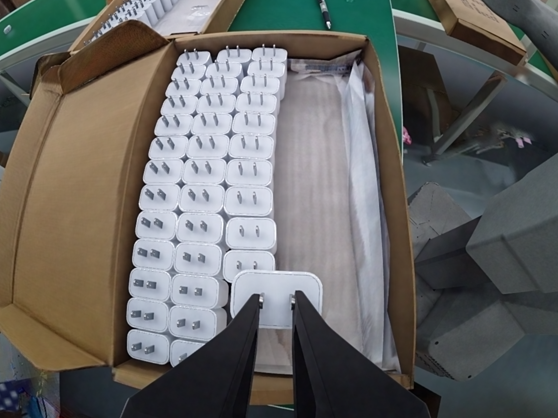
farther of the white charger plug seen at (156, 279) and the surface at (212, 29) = surface at (212, 29)
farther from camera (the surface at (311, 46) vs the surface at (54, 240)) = surface at (311, 46)
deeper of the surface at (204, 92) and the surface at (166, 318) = surface at (204, 92)
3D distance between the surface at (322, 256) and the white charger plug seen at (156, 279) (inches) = 6.1
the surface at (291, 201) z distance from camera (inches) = 10.8
